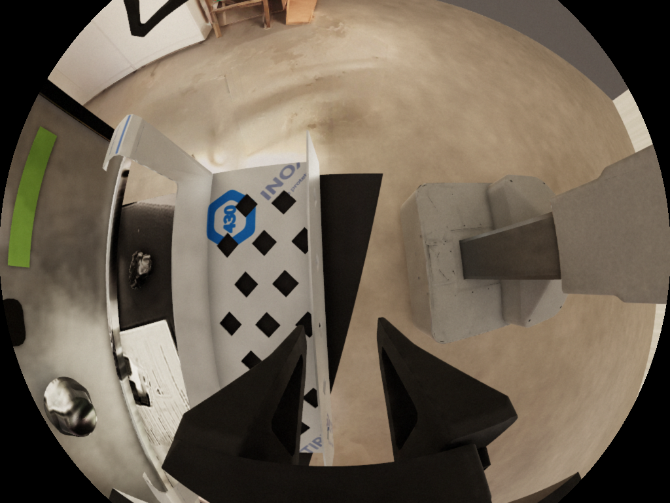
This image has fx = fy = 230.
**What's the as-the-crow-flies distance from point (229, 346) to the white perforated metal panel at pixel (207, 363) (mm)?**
approximately 22 millimeters

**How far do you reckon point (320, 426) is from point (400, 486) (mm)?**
approximately 94 millimeters

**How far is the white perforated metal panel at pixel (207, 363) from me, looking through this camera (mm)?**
approximately 135 millimeters

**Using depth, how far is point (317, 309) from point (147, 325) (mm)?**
approximately 163 millimeters

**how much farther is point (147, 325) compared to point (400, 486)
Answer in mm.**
approximately 124 millimeters

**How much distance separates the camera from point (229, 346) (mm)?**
approximately 148 millimeters

